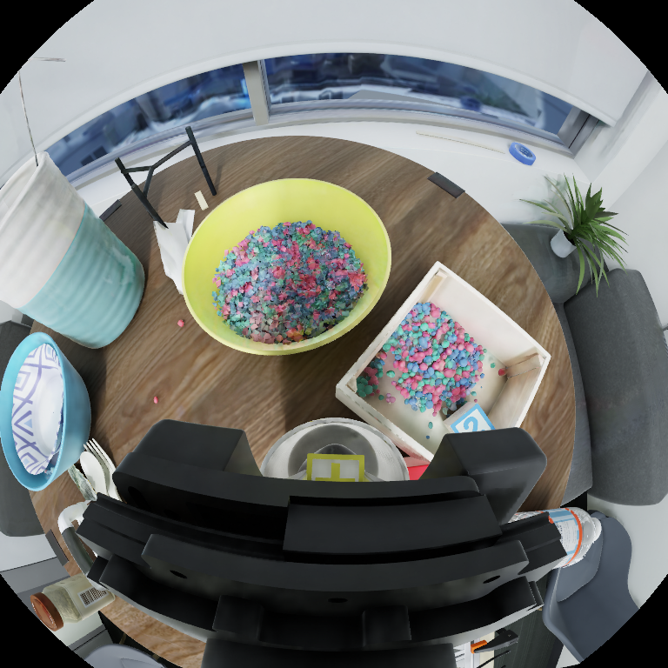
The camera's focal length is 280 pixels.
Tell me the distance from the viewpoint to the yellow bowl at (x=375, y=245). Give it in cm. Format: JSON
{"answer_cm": 23}

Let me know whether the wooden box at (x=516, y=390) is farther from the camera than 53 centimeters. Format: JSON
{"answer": false}

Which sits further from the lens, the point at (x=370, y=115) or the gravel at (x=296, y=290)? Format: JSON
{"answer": "point at (x=370, y=115)"}

